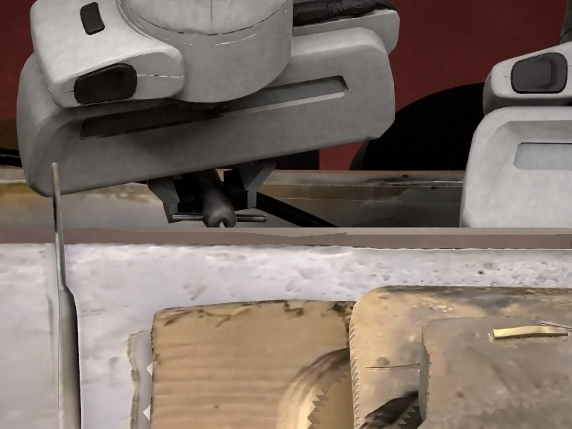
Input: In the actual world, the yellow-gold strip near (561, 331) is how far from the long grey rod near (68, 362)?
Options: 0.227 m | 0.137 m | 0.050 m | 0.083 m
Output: 0.227 m
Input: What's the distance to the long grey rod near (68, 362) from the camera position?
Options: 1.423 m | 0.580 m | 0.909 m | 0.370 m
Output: 0.909 m
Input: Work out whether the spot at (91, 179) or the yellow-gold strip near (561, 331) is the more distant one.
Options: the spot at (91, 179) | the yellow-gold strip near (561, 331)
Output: the spot at (91, 179)
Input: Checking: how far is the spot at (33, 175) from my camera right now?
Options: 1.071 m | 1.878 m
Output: 1.071 m
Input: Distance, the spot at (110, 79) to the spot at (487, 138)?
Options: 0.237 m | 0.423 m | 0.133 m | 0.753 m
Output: 0.237 m
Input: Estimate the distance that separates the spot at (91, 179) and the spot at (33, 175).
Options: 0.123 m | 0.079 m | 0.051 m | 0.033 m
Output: 0.033 m
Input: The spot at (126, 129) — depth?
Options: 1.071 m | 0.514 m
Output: 1.071 m
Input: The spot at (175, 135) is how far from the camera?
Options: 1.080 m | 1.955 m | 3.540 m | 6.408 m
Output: 1.080 m
